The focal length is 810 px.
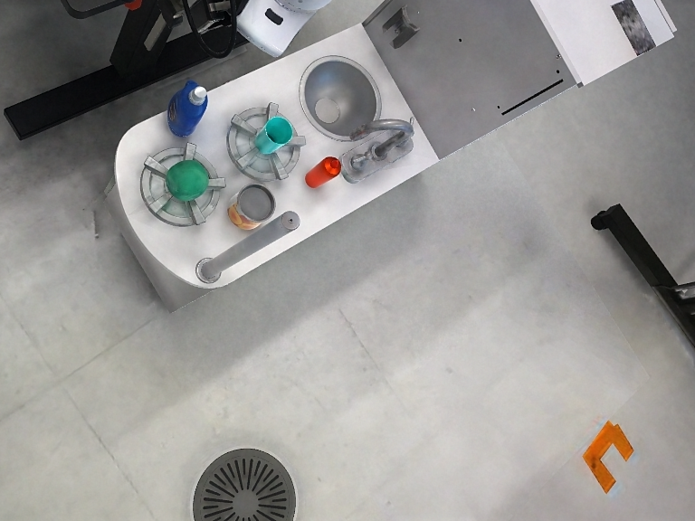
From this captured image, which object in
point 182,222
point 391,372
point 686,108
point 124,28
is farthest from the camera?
point 686,108

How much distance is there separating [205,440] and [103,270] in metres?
0.42

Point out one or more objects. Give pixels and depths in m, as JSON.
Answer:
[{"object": "green ball", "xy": [182, 187], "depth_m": 1.249}, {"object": "blue detergent bottle", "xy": [179, 109], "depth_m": 1.260}, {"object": "tap spout", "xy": [385, 124], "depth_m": 1.319}, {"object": "toy sink basin", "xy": [335, 95], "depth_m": 1.545}, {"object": "turquoise cup", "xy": [277, 128], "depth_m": 1.363}]

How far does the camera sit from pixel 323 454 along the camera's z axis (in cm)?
180.9

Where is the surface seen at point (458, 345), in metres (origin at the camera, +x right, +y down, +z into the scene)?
(0.273, 0.209, 2.016)

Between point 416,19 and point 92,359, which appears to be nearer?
point 416,19

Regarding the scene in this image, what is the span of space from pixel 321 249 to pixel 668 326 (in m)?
1.07

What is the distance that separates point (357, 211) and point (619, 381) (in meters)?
0.87

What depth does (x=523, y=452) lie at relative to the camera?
80.17 inches

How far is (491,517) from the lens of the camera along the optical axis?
1.96m

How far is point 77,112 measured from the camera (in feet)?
5.45

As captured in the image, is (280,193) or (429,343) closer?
(280,193)

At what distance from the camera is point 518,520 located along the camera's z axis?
78.41 inches

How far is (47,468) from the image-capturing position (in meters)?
1.56

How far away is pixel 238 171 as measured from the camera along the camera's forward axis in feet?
4.48

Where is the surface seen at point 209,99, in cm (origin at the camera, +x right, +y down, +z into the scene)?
(-23.5, -27.4, 136.7)

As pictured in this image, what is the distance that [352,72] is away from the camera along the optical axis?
4.986 feet

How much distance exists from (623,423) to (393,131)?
116.1cm
